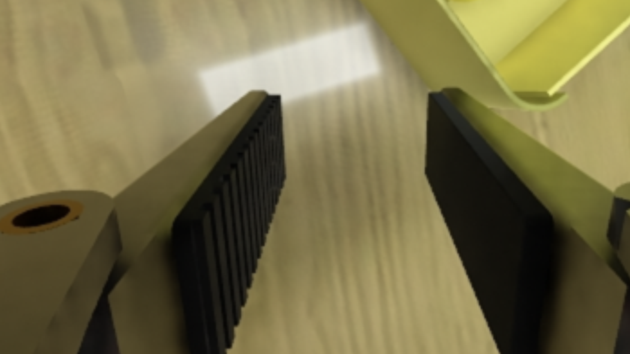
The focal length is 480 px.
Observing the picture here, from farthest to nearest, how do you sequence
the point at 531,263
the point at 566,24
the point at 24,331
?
the point at 566,24
the point at 531,263
the point at 24,331

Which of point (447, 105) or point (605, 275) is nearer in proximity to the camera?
point (605, 275)

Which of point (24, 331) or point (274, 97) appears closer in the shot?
point (24, 331)

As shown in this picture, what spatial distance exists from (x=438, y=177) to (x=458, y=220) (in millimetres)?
18

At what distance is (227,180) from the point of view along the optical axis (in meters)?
0.062

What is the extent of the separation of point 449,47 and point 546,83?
0.093ft

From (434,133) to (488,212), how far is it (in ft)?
0.131

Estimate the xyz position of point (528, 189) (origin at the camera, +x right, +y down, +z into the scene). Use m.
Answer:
(0.025, 0.001, 0.054)

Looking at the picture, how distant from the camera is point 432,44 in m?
0.136

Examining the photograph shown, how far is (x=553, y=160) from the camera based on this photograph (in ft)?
0.195

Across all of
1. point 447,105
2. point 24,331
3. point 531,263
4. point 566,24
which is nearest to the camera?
point 24,331

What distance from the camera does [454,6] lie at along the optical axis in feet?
0.549

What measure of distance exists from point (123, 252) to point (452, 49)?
0.107 meters

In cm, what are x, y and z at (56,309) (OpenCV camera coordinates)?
(-1.4, 0.7, 2.9)

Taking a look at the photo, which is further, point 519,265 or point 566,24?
point 566,24

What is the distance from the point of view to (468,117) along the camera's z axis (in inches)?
3.24

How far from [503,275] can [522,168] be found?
1.4 cm

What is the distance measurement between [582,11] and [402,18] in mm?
62

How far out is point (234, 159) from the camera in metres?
0.068

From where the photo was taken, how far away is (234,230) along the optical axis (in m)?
0.065

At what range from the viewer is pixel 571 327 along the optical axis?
0.044 m

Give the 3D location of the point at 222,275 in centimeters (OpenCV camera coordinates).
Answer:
(-1.1, 1.2, 5.8)

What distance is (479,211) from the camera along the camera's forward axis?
6.5cm
